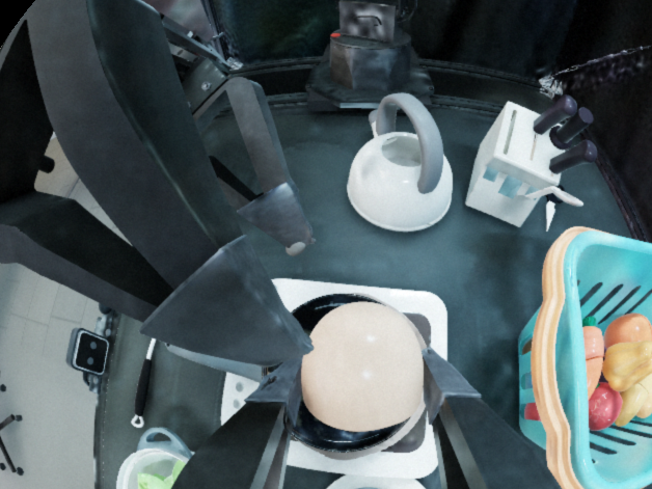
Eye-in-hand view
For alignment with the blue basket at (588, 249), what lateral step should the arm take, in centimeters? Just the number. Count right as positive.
+16.1
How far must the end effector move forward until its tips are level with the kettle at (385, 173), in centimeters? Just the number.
19.8
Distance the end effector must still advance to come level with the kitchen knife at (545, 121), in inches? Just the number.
6.4
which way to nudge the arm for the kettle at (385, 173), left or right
right
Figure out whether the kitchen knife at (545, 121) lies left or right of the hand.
right
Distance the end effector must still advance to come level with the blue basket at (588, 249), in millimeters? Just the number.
66
